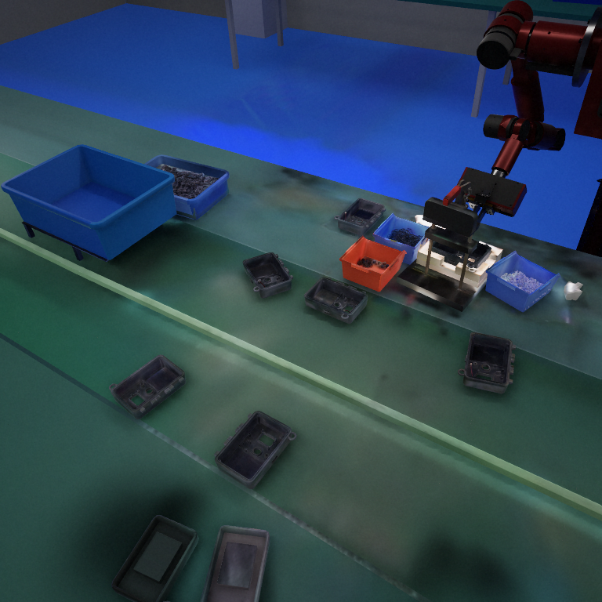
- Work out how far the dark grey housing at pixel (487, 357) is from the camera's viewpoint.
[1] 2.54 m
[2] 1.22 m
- [2] 1.22 m
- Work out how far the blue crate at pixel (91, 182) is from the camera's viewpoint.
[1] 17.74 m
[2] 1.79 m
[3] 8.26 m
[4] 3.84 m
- [2] 1.79 m
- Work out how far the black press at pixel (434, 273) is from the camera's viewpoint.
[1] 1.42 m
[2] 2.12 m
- [1] 1.42 m
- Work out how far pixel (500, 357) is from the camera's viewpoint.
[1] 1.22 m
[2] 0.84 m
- [1] 1.22 m
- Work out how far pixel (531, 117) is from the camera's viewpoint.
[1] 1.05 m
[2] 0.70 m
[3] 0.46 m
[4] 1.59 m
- [4] 1.59 m
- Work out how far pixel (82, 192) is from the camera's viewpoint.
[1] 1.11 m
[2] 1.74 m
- [2] 1.74 m
